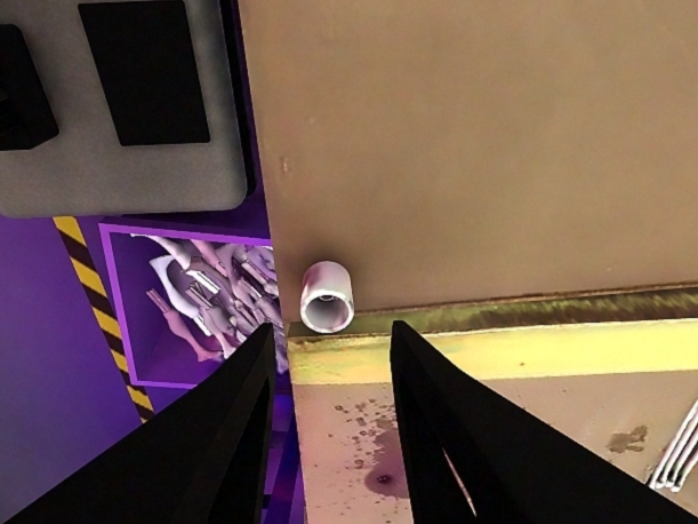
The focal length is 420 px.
Operator: Less than 8.3 inches from the camera: is that where the small white hollow cylinder located at (321,280) is? (Y/N)
Robot: Y
Operator: Between the small white hollow cylinder located at (321,280) and the cotton swab located at (671,477), what's the distance? Report lengths in inches. Leave out the unit.
Robot: 8.3
Operator: what is distance of the spot at (456,290) to the camera
Report lengths in inches. Leave out the unit.
Robot: 5.8
